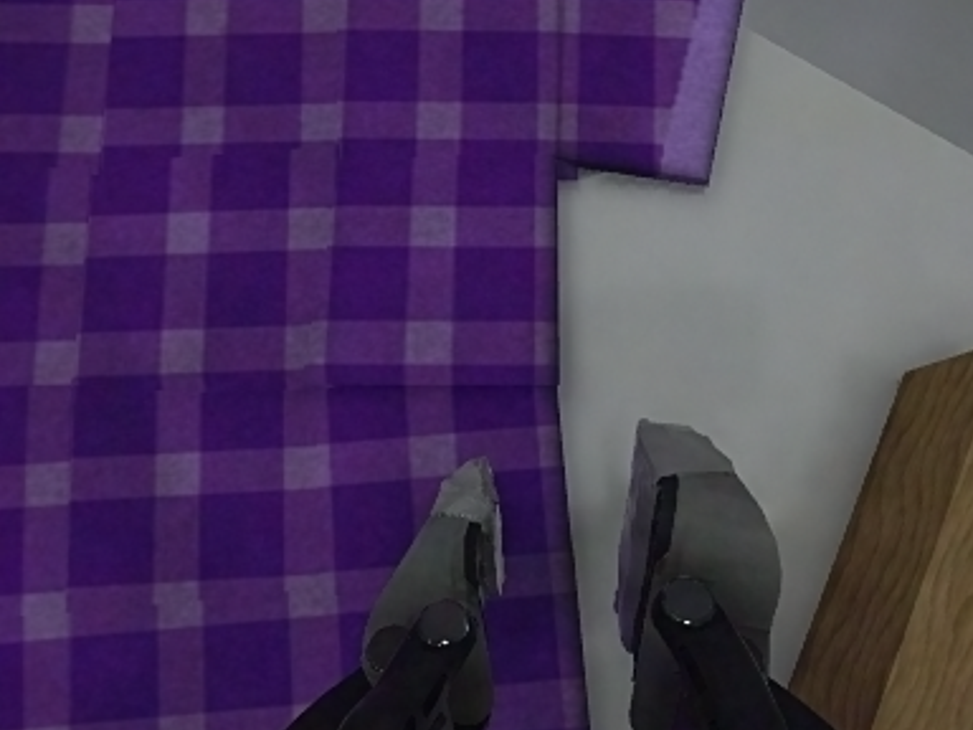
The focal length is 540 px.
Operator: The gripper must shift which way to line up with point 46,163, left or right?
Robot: left
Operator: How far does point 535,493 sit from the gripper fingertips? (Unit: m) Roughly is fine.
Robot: 0.04m
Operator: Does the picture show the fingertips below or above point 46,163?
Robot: below
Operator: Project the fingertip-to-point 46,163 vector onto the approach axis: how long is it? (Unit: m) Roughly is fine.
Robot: 0.09m
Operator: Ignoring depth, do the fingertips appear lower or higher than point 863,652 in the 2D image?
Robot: higher
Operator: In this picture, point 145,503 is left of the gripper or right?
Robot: left
